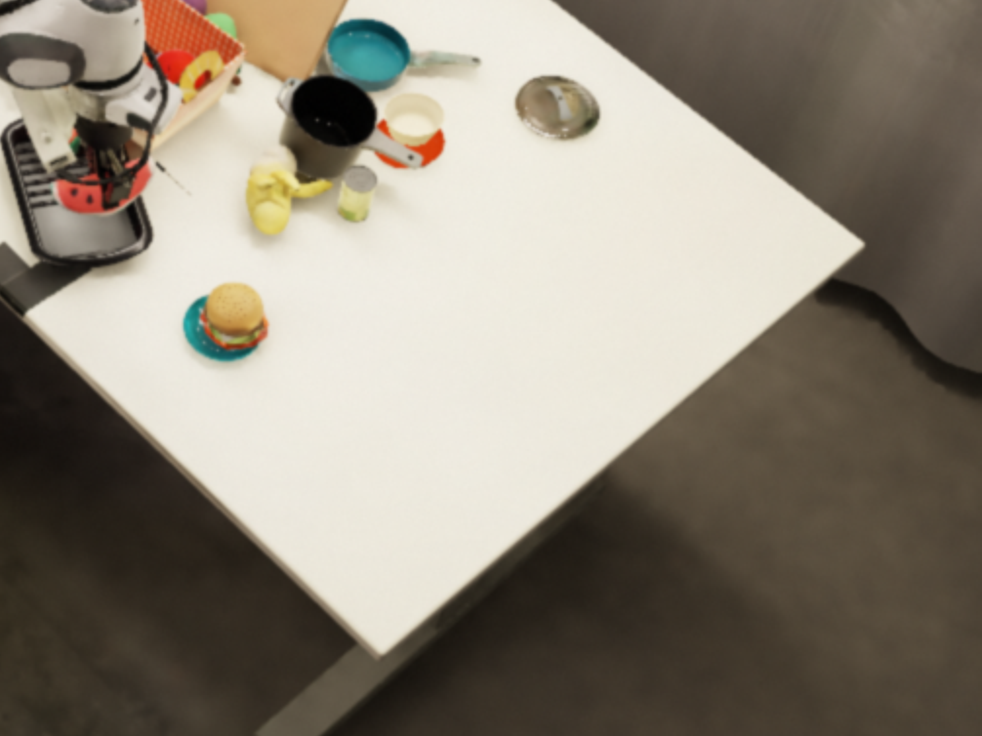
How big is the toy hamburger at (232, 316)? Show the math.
Physical size ≈ 8.0 cm
Endpoints: (223, 283), (242, 347)
Size in pixels = √((242 - 223)² + (347 - 283)²) = 67 px
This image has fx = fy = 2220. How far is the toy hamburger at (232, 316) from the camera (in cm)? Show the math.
Distance from the camera = focal length · physical size / size in pixels = 2220 · 8.0 / 67 = 265.1 cm
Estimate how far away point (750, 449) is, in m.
3.63
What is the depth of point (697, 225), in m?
2.88
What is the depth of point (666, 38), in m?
3.67
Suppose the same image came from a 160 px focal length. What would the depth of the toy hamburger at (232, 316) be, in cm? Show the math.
Distance from the camera = focal length · physical size / size in pixels = 160 · 8.0 / 67 = 19.1 cm
